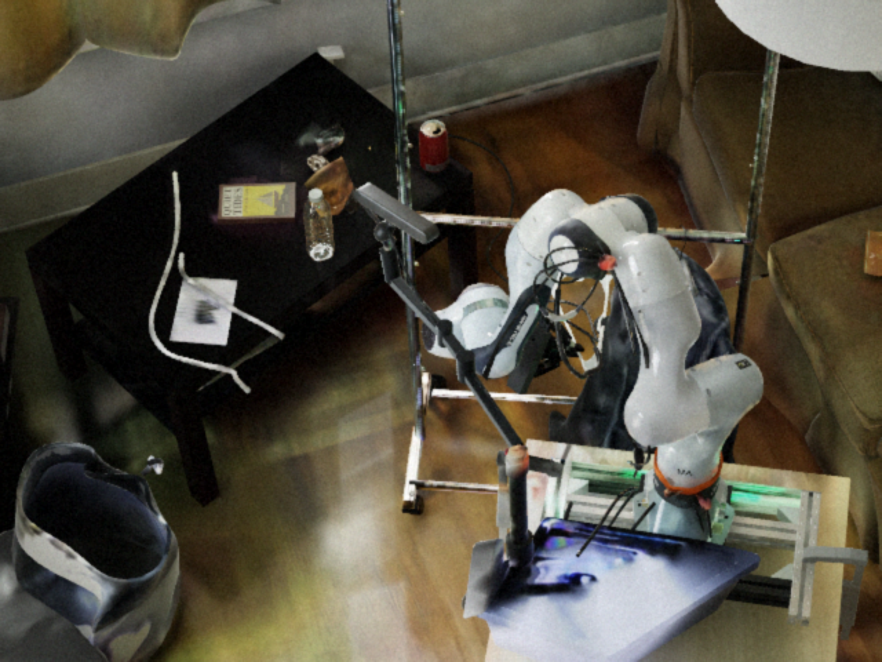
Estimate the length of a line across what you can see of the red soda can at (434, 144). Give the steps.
Physical size ≈ 12.4 cm
Edge pixels: (434, 120), (434, 172)
Apparent size = 172 − 120 = 52 px
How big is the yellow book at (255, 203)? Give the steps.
Physical size ≈ 17.3 cm
Edge pixels: (219, 204), (294, 202)
Apparent size = √((294 − 219)² + (204 − 202)²) = 75 px
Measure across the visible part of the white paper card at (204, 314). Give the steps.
Physical size ≈ 12.4 cm
Edge pixels: (176, 309), (230, 320)
Apparent size = √((230 − 176)² + (320 − 309)²) = 55 px
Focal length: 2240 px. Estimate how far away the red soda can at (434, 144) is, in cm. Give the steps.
Distance from the camera = focal length × physical size / apparent size = 2240 × 12.4 / 52 = 534.2 cm
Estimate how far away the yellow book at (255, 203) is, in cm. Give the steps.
Distance from the camera = focal length × physical size / apparent size = 2240 × 17.3 / 75 = 516.7 cm
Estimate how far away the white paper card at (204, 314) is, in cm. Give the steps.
Distance from the camera = focal length × physical size / apparent size = 2240 × 12.4 / 55 = 505.0 cm
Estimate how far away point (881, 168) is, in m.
5.15
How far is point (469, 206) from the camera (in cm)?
526.3
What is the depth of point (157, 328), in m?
4.93
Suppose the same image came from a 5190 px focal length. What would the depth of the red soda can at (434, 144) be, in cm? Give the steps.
Distance from the camera = focal length × physical size / apparent size = 5190 × 12.4 / 52 = 1237.6 cm
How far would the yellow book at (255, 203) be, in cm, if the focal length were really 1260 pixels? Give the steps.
Distance from the camera = focal length × physical size / apparent size = 1260 × 17.3 / 75 = 290.6 cm
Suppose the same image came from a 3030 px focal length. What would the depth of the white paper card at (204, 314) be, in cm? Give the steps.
Distance from the camera = focal length × physical size / apparent size = 3030 × 12.4 / 55 = 683.1 cm
